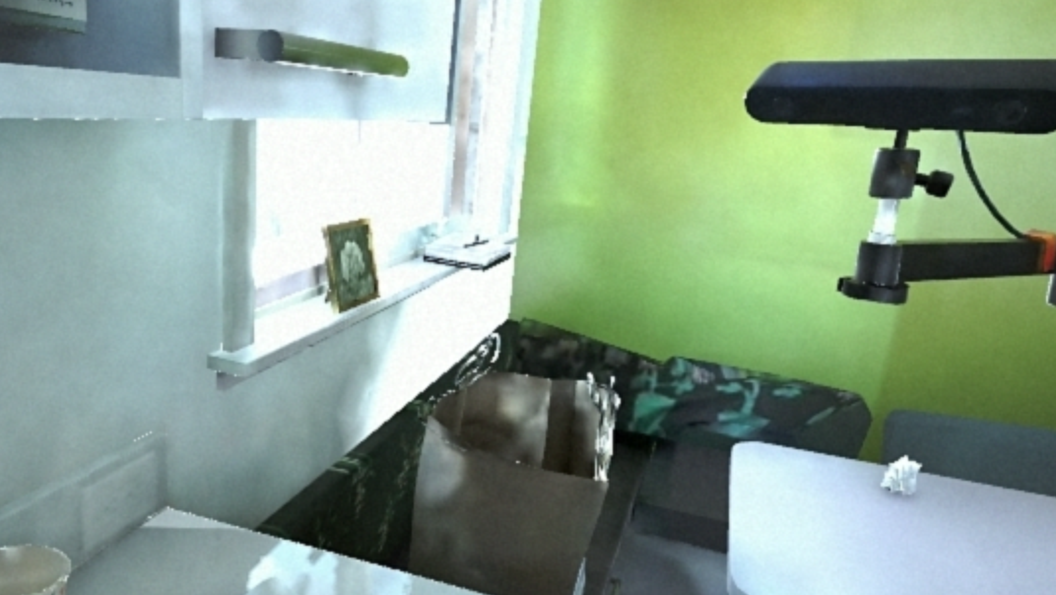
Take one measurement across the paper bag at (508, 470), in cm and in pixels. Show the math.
Real size ≈ 23.2 cm
Edges: (421, 451), (606, 491)
Size in pixels = √((606 − 421)² + (491 − 451)²) = 189 px
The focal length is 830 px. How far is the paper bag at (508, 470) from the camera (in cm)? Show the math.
Depth = focal length × real size ÷ size in pixels = 830 × 23.2 ÷ 189 = 101.9 cm
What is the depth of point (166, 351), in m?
1.04
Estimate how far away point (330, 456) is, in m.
1.57
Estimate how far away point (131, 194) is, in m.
0.93
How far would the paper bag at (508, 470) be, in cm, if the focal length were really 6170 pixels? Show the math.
Depth = focal length × real size ÷ size in pixels = 6170 × 23.2 ÷ 189 = 757.4 cm
